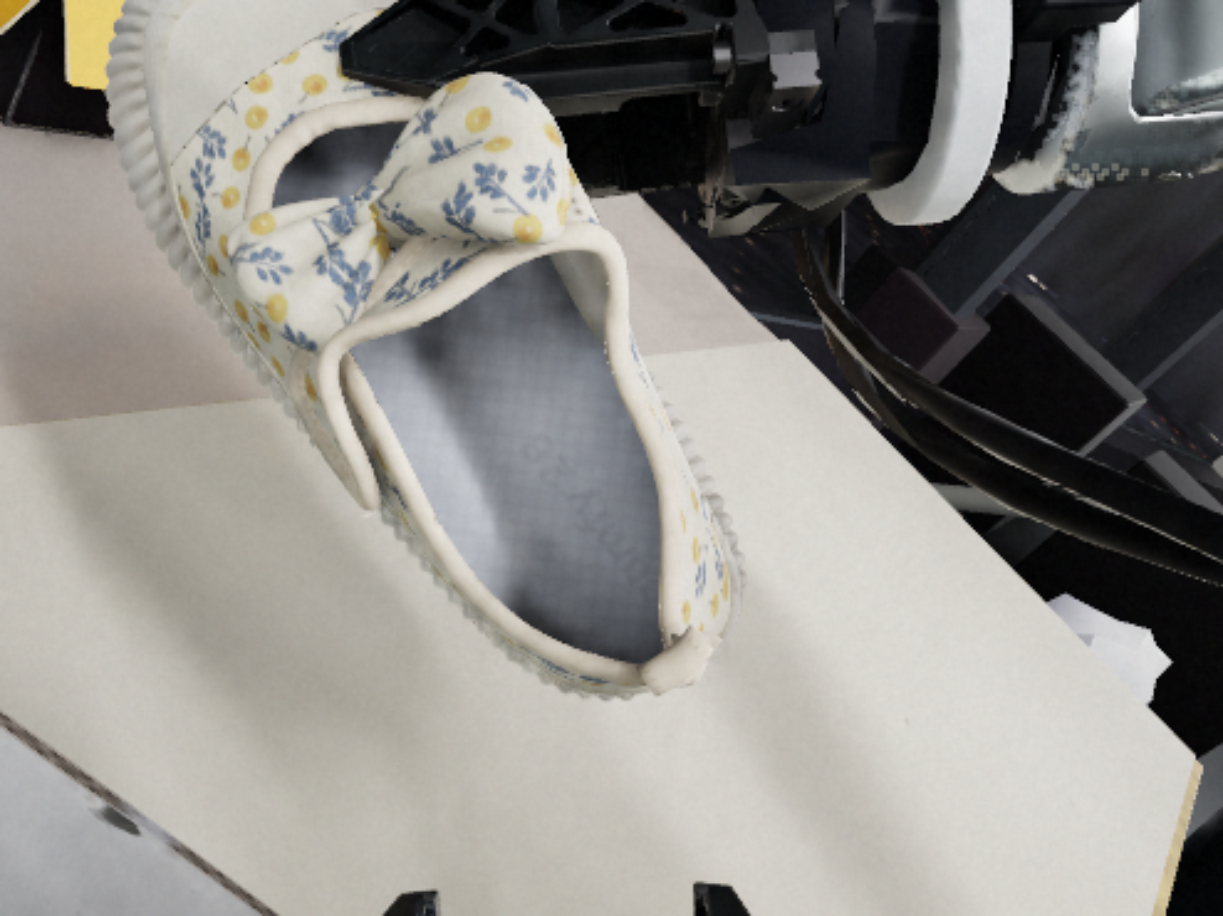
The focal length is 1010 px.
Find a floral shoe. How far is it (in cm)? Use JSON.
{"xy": [449, 256], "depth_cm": 16.4}
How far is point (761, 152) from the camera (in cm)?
20.3
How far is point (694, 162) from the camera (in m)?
0.245
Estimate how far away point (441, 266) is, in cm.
16.3
